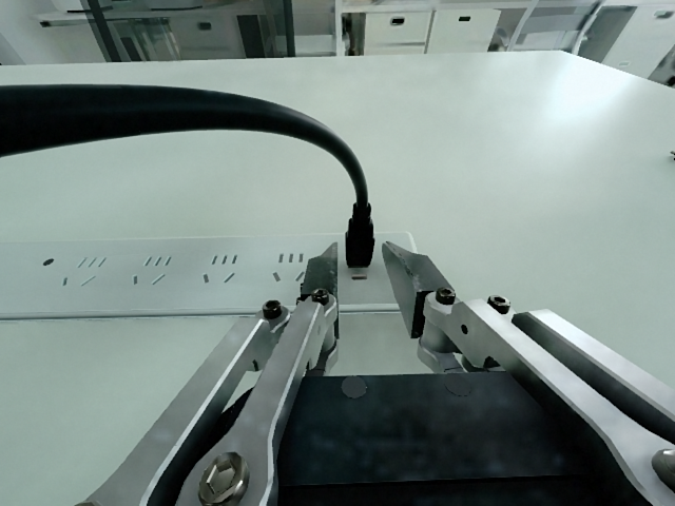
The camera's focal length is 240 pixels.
I want to know how far the surface at [142, 304] is from the camera. Measure in mm. -> Depth: 131 mm.
Check if the usb cable plug at [358, 251] is closer to camera than the surface at [168, 66]. (Y/N) -> Y
How far off is the black usb cable at [93, 114] from whoever took this picture in mm? -> Approximately 25 mm.
Pick the farther one: the surface at [529, 263] or the surface at [399, 352]. -> I think the surface at [529, 263].
what is distance of the surface at [14, 196] to the camera
Measure in mm. -> 206 mm or so.
Quick check: how far is the black usb cable at [93, 114] from the usb cable plug at [358, 251] in mm? -> Just about 113 mm.
From the camera, how far is the surface at [322, 234] in mm? -> 164 mm or so.
